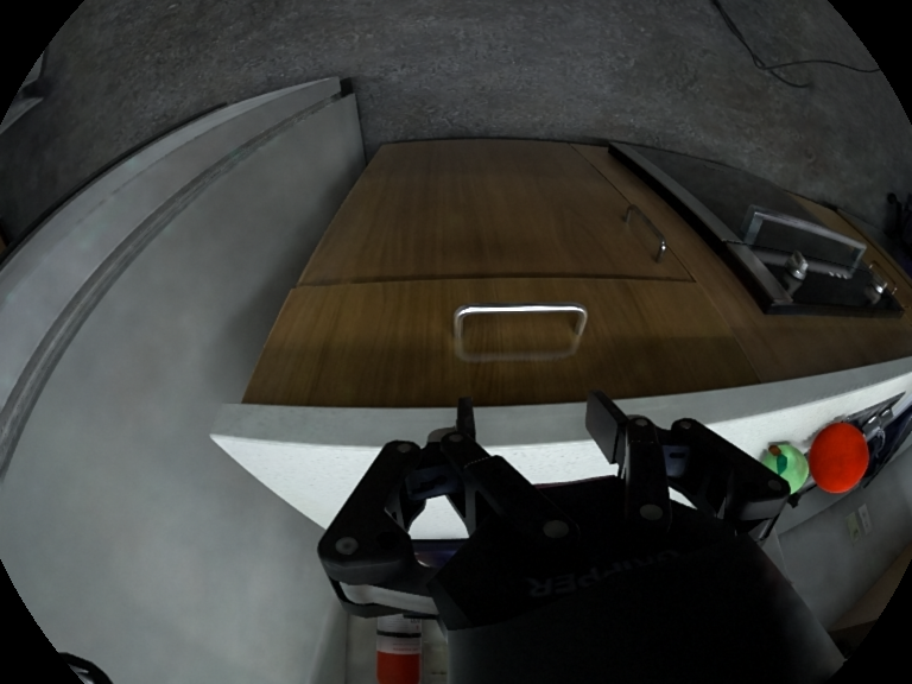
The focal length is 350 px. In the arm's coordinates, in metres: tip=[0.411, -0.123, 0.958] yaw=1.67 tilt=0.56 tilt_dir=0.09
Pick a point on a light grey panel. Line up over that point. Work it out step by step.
Light grey panel: pixel (108, 230)
Where the gripper would land: (467, 111)
Gap right in the image ≈ -0.288 m
Gap up in the image ≈ 0.103 m, ignoring height (the point only appears below the landing spot because of the viewpoint)
Image right, in the arm's axes = (cos(yaw), sin(yaw)) = (cos(1.67), sin(1.67)) = (-0.099, 0.995)
Image up, in the arm's axes = (-sin(yaw), cos(yaw)) = (-0.995, -0.099)
Move = gap right * image right + gap up * image up = -0.288 * (-0.099, 0.995) + 0.103 * (-0.995, -0.099) = (-0.074, -0.297) m
Target = tip + move = (0.411, -0.123) + (-0.074, -0.297) = (0.337, -0.420) m
Distance to move = sqrt((-0.074)^2 + (-0.297)^2) = 0.306 m
Lined up already (within 0.02 m)? 0.306 >= 0.02, so no
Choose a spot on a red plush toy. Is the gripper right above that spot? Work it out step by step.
Red plush toy: pixel (836, 444)
Where the gripper would land: (467, 111)
Gap right in the image ≈ 0.387 m
Gap up in the image ≈ -0.099 m
Image right, in the arm's axes = (cos(yaw), sin(yaw)) = (cos(1.67), sin(1.67)) = (-0.099, 0.995)
Image up, in the arm's axes = (-sin(yaw), cos(yaw)) = (-0.995, -0.099)
Move = gap right * image right + gap up * image up = 0.387 * (-0.099, 0.995) + (-0.099) * (-0.995, -0.099) = (0.060, 0.395) m
Target = tip + move = (0.411, -0.123) + (0.060, 0.395) = (0.471, 0.272) m
Distance to move = sqrt(0.060^2 + 0.395^2) = 0.400 m
Lined up (within 0.02 m)? 0.400 >= 0.02, so no
